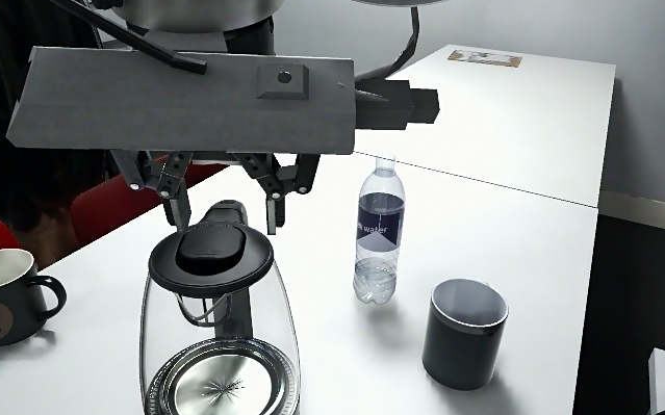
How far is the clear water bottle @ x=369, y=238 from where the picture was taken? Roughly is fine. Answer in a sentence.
The range from the camera to the clear water bottle @ x=369, y=238 is 67cm.
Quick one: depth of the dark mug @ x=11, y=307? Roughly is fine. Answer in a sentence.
The dark mug @ x=11, y=307 is at a depth of 61cm.
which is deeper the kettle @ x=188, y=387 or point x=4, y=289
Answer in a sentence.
Between the kettle @ x=188, y=387 and point x=4, y=289, the greater distance from the camera belongs to point x=4, y=289.
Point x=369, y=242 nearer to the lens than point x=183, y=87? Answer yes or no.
No
